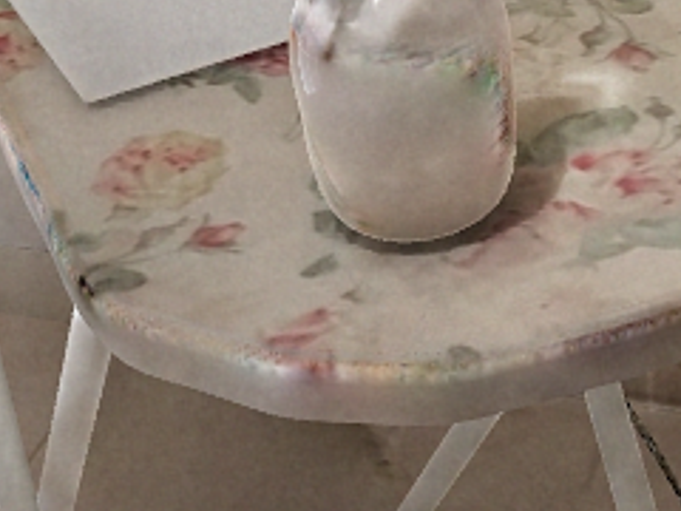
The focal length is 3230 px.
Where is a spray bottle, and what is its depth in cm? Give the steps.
Pixel: (415, 80)
Edges: (292, 70), (512, 70)
Size in pixels = 512 − 292 = 220 px
Physical size ≈ 8.6 cm
Depth = focal length × physical size ÷ size in pixels = 3230 × 8.6 ÷ 220 = 126.3 cm
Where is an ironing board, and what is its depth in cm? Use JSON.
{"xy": [637, 180], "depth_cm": 129.4}
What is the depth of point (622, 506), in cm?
187.4
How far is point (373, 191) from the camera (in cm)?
123.5
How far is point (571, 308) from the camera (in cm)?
121.9
